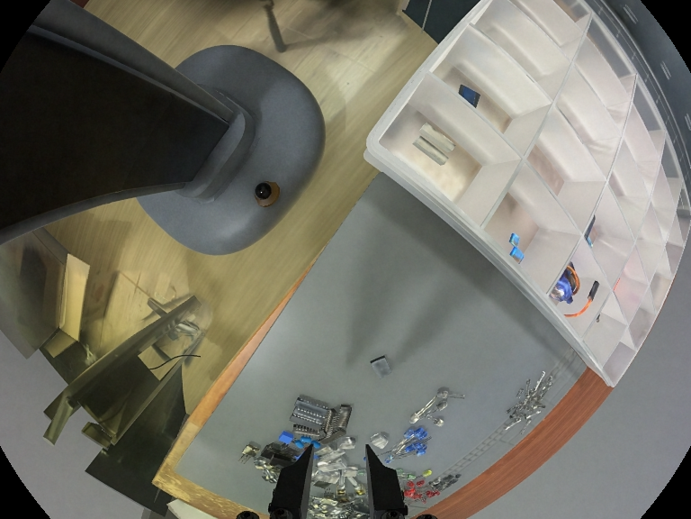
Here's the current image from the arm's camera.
Question: Compare the depth of the spot at (387, 498) and the spot at (578, 67). Which is farther?
Options: the spot at (387, 498) | the spot at (578, 67)
Answer: the spot at (578, 67)

Question: Compare the depth of the gray mat @ (453, 339) and the spot at (228, 232). Which is farther?
Options: the spot at (228, 232) | the gray mat @ (453, 339)
Answer: the spot at (228, 232)

Question: Compare the depth of the spot at (413, 218) and the spot at (527, 362). Which is farther?
Options: the spot at (413, 218) | the spot at (527, 362)
Answer: the spot at (527, 362)

